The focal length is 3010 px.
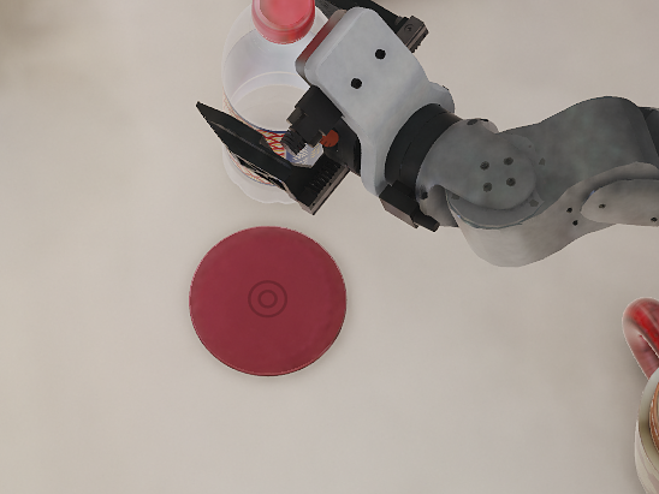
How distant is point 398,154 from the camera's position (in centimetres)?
154.9

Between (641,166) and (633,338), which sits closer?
(641,166)

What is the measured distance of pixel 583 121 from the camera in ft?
4.98

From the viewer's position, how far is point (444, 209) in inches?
61.17

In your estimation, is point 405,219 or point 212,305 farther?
point 212,305

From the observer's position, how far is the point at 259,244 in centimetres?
172.8

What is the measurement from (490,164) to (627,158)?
6.9 cm

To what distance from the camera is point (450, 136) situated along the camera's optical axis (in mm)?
1535

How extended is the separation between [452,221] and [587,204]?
0.08 meters

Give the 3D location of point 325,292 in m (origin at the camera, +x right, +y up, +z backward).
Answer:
(-0.002, -0.026, -1.719)

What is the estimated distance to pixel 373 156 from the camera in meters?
1.54

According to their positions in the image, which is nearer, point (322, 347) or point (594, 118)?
point (594, 118)

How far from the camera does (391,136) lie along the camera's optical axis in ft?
5.07

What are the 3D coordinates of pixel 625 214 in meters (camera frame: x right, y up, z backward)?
(0.151, 0.016, -1.531)

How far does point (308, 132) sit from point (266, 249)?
222mm

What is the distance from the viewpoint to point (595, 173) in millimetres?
1503

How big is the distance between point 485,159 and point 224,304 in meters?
0.25

